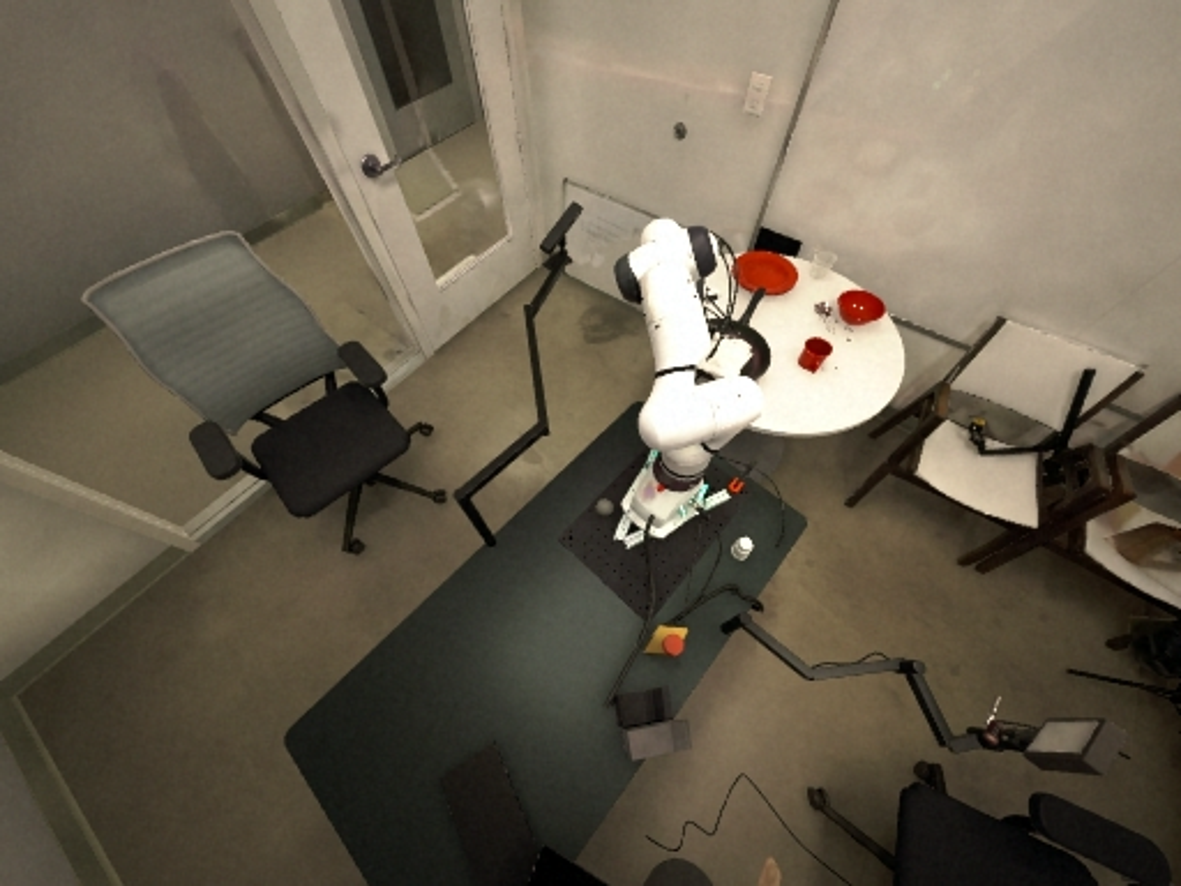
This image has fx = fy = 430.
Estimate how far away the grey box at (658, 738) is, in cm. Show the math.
Physical size: about 12.8 cm
Endpoints: (625, 745), (689, 732)
Apparent size = sqrt((689 - 625)^2 + (745 - 732)^2) = 65 px
Distance = focal length * physical size / apparent size = 430 * 12.8 / 65 = 84.7 cm
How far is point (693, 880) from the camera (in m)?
1.378
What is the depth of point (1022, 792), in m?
1.490
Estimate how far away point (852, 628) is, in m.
1.763
